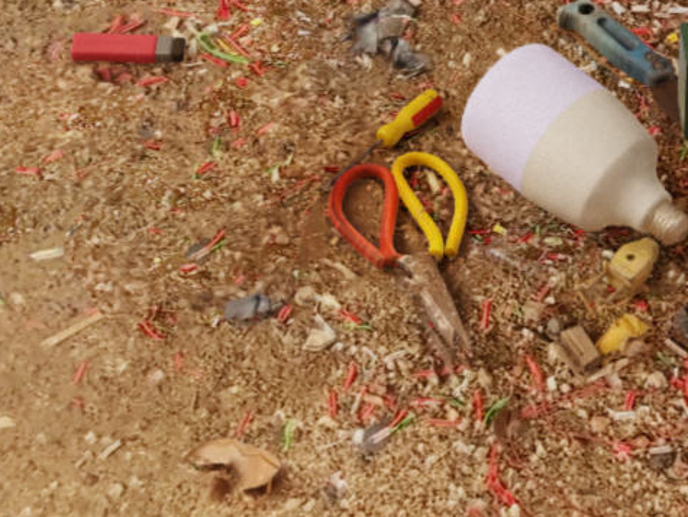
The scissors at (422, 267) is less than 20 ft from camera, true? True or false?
true
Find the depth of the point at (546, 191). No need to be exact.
9 ft
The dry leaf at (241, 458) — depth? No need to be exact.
9 ft
